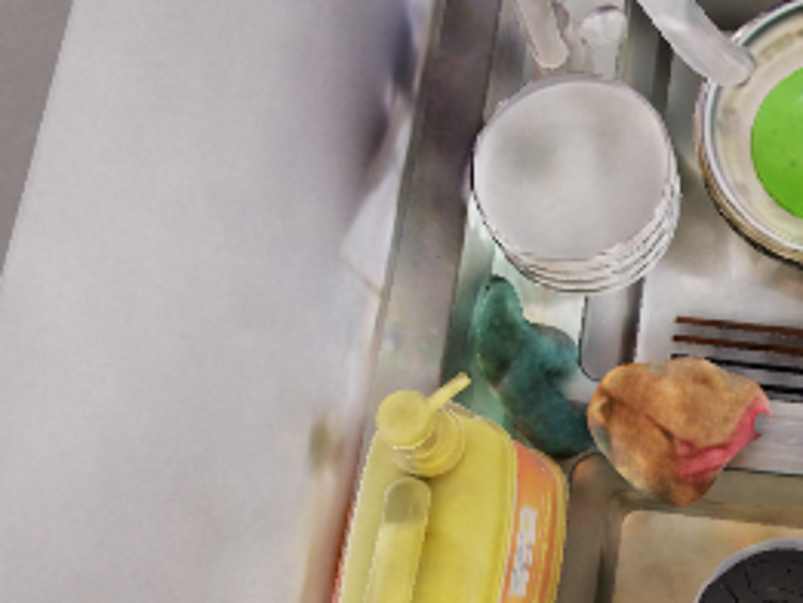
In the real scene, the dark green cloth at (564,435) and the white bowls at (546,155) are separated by twenty centimetres, point to point.
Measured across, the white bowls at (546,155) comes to thirteen centimetres.
